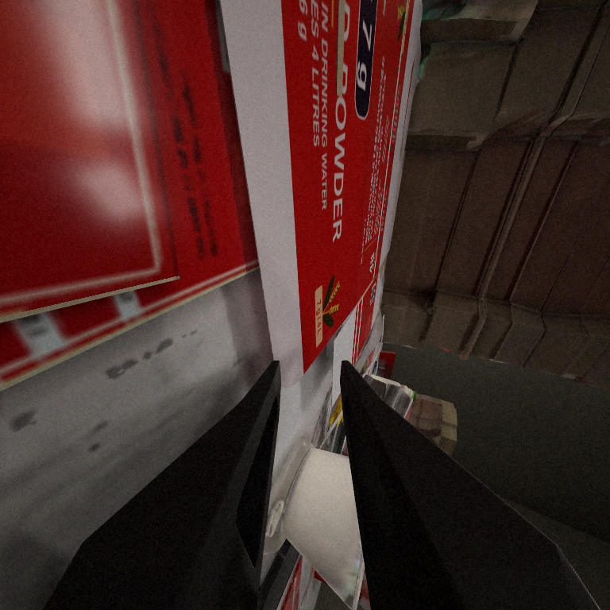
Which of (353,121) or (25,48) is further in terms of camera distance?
(353,121)

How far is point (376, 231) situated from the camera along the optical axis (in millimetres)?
215

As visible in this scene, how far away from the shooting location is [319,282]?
0.128 meters

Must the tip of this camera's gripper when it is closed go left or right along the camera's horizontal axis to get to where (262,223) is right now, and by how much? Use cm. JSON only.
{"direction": "left", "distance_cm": 1.7}

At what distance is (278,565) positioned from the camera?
22.4 cm

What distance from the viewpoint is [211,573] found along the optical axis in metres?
0.038

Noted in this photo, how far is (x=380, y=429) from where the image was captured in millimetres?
59

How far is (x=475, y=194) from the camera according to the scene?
12.93 inches

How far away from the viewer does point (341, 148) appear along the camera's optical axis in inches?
4.51

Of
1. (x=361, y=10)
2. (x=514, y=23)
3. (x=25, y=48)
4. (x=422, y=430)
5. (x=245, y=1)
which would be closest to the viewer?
(x=25, y=48)

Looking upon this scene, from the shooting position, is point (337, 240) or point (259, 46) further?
point (337, 240)

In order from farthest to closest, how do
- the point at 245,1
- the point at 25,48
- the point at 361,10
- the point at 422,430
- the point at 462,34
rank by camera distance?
the point at 422,430, the point at 462,34, the point at 361,10, the point at 245,1, the point at 25,48

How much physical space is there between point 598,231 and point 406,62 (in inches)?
13.50

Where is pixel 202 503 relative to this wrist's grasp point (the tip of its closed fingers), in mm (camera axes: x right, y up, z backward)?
(-21, -4, 68)

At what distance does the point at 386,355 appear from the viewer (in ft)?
4.359

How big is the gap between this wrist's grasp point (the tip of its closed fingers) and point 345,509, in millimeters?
133

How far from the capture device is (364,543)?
0.241 ft

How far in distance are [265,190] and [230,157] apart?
14 mm

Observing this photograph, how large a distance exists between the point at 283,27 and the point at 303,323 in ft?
0.348

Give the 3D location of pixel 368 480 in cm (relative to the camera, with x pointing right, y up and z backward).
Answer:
(2.2, -6.1, -8.0)

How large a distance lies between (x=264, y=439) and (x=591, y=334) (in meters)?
0.466

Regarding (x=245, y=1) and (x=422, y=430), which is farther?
(x=422, y=430)

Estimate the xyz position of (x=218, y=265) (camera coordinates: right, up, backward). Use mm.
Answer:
(-26, 12, -71)

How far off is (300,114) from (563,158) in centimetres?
39.8

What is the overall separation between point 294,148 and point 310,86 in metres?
0.023

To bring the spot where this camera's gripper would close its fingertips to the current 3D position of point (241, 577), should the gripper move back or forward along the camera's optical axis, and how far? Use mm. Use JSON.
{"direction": "back", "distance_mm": 55}

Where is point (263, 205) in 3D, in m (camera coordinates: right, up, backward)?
(-0.014, 0.033, -0.076)
